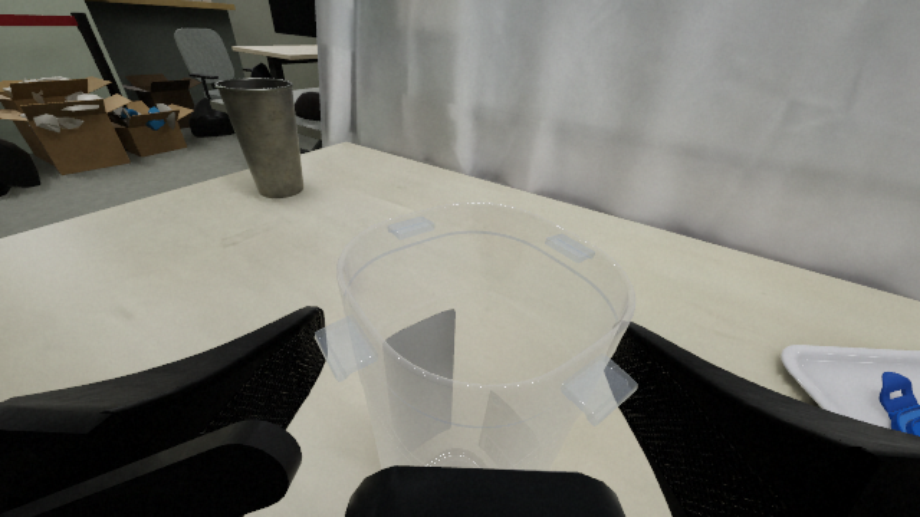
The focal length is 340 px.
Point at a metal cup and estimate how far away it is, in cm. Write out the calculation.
Pixel: (253, 104)
Opposite edges: (252, 77), (266, 197)
Span in the image = sqrt((266 - 252)^2 + (197 - 77)^2) = 121 px
True span ≈ 16.0 cm
Distance = focal length * true span / span in the image = 340 * 16.0 / 121 = 45.0 cm
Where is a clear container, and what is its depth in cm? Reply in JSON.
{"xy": [508, 326], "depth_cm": 15.2}
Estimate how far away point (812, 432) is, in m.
0.054
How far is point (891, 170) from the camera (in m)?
0.354
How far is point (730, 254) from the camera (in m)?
0.439
